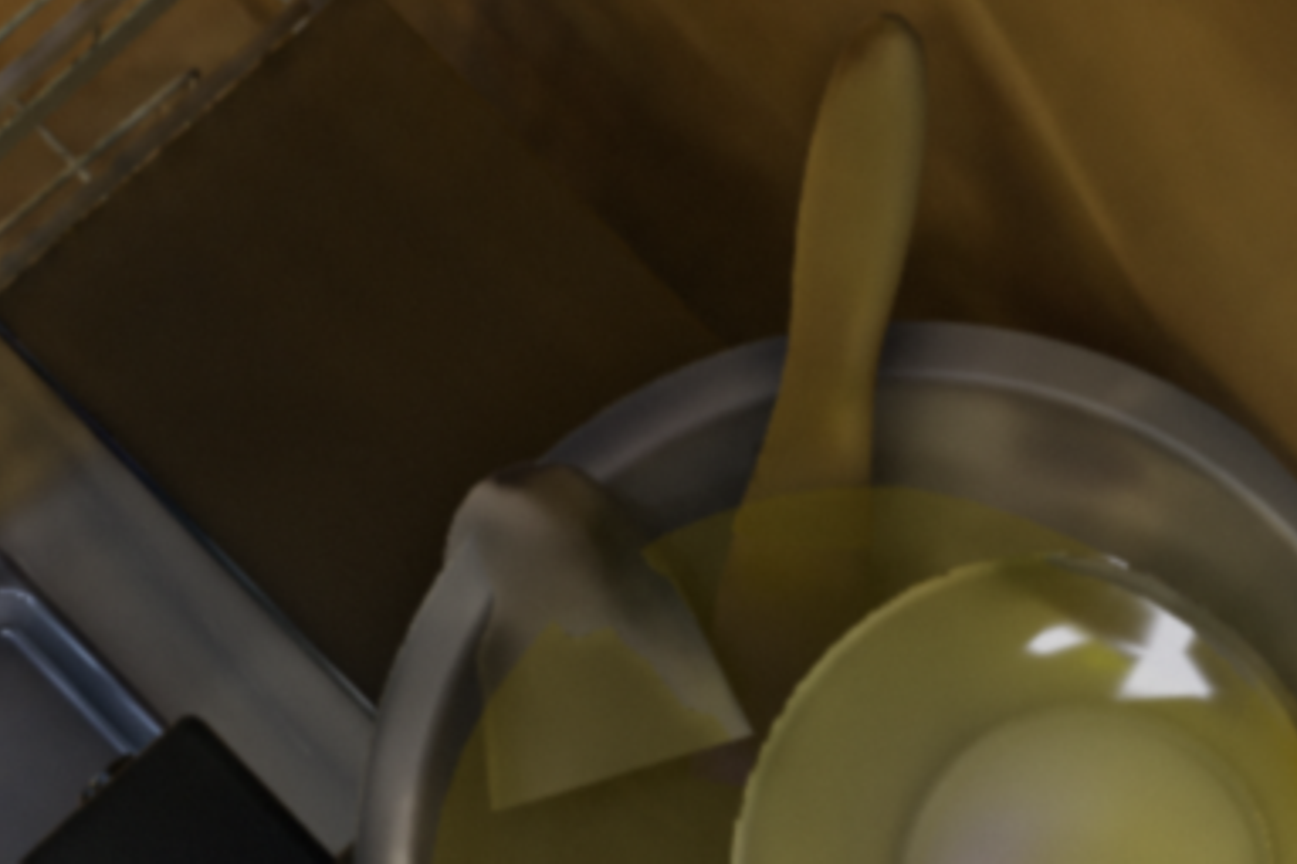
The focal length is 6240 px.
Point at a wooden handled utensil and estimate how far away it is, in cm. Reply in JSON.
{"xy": [844, 340], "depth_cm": 98.7}
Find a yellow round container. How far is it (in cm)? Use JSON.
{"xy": [1153, 587], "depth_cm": 99.7}
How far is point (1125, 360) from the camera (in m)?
1.03
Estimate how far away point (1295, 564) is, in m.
1.01
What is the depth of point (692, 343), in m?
1.06
